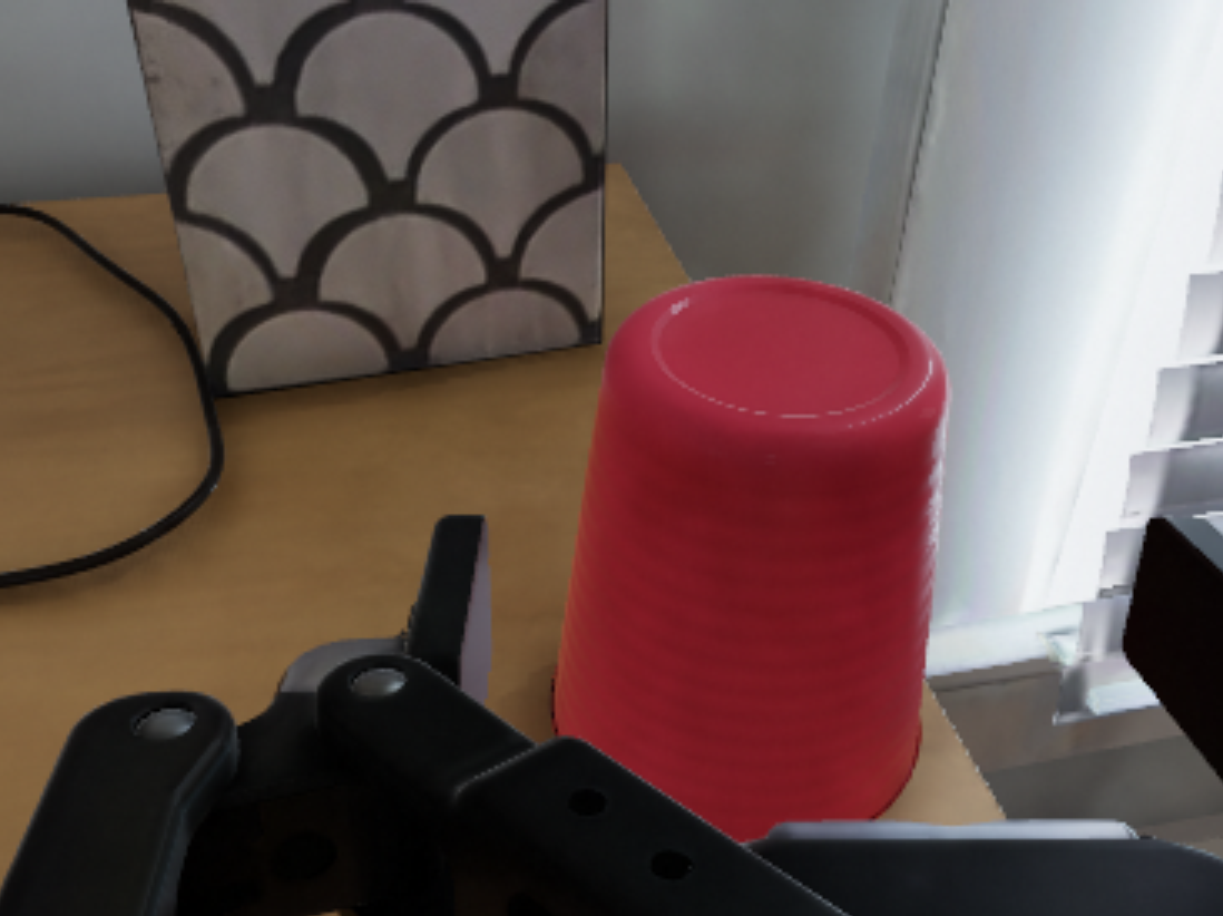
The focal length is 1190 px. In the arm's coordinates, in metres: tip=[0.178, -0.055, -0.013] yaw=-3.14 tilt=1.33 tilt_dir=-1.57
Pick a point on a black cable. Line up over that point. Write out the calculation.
Black cable: pixel (5, 208)
Spot straight below the gripper: (762, 756)
Error right in the image ≈ -0.226 m
Error up in the image ≈ 0.248 m
Image right, in the arm's axes = (cos(yaw), sin(yaw)) = (cos(-3.14), sin(-3.14)) = (-1.000, -0.002)
Image up, in the arm's axes = (-sin(yaw), cos(yaw)) = (0.002, -1.000)
Move = error right × image right + error up × image up = -0.226 × (-1.000, -0.002) + 0.248 × (0.002, -1.000) = (0.226, -0.248) m
Target = tip + move = (0.178, -0.055) + (0.226, -0.248) = (0.404, -0.303) m
Distance to move = √(0.226² + (-0.248)²) = 0.336 m
Lined up to begin with (within 0.02 m)? 0.336 ≥ 0.02, so no
